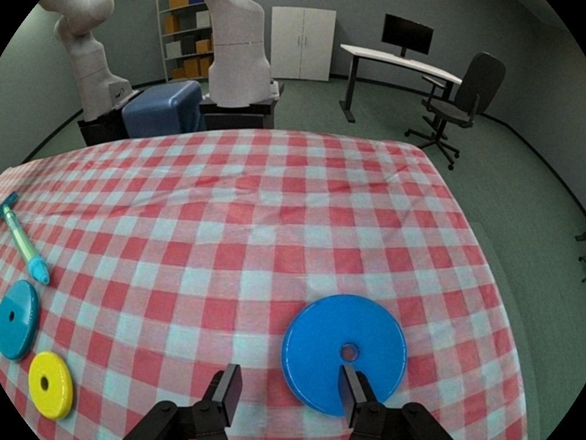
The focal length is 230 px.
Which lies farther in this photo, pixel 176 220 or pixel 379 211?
pixel 379 211

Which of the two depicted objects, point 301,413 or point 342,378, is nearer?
point 342,378

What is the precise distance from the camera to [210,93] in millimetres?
467

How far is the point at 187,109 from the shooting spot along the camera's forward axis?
21.94 inches

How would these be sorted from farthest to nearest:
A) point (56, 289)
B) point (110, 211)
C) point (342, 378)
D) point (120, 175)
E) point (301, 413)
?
1. point (120, 175)
2. point (110, 211)
3. point (56, 289)
4. point (301, 413)
5. point (342, 378)

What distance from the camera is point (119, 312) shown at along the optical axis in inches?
6.83

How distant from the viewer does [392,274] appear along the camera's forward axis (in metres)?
0.224

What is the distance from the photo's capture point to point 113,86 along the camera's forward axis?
1.548ft

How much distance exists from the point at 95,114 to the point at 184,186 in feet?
1.793

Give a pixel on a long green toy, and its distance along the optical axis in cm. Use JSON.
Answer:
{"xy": [42, 271], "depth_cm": 15.7}

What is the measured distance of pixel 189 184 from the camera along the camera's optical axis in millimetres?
296

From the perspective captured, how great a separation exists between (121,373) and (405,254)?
12.59 inches

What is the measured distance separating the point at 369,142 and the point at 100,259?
1.546ft

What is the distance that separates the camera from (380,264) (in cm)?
23.2

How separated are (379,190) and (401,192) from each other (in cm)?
3.6

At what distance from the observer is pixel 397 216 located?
0.920ft

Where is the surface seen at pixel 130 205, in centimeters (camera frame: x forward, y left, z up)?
(26.7, 22.6, 2.0)

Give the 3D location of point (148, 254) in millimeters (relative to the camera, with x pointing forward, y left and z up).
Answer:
(222, 162, -39)
